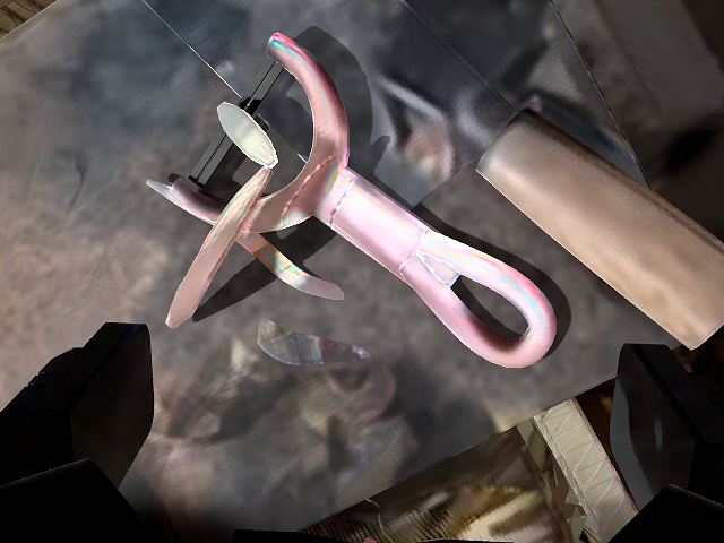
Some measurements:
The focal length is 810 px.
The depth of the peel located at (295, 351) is 27.6 centimeters.
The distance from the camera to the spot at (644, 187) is 24.0 centimeters.
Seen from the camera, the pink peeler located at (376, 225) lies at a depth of 27.0 centimeters.
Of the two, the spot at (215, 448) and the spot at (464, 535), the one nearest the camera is the spot at (215, 448).
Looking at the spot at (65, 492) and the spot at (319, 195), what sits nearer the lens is the spot at (65, 492).
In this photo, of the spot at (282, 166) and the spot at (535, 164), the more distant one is the spot at (282, 166).
